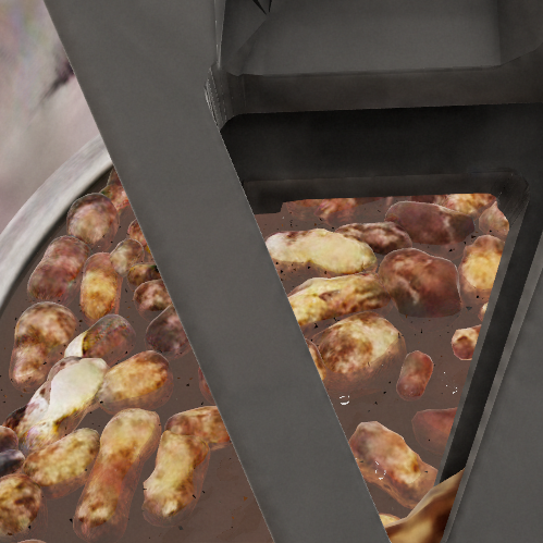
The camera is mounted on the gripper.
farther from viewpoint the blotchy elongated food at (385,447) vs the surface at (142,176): the blotchy elongated food at (385,447)
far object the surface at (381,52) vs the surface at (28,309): the surface at (28,309)
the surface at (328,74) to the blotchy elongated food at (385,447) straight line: 48.8 centimeters
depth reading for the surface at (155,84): 10.9 centimeters
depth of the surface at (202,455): 59.5 centimeters
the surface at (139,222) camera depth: 11.2 centimeters
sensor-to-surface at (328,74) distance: 11.4 centimeters
